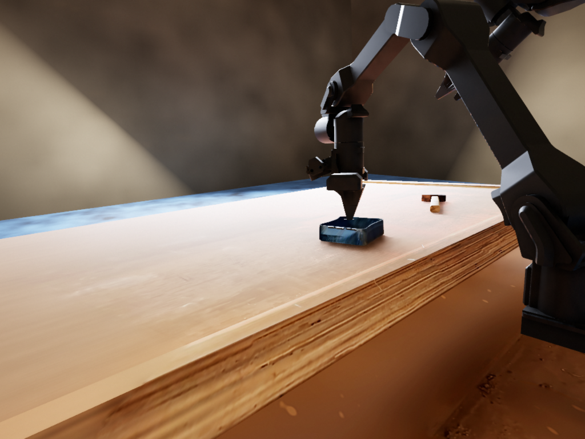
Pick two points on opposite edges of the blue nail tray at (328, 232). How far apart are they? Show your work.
True span: about 13.9 cm
Edges: (319, 228), (383, 232)
Span in pixels = sqrt((383 - 319)^2 + (232 - 228)^2) = 64 px
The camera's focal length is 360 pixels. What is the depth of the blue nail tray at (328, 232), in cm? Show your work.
Depth = focal length * true span / span in pixels = 360 * 13.9 / 64 = 78.2 cm
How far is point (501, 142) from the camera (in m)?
0.38
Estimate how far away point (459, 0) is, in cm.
43.9
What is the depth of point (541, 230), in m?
0.32
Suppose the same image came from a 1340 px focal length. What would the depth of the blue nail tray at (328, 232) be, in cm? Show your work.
Depth = focal length * true span / span in pixels = 1340 * 13.9 / 64 = 291.0 cm
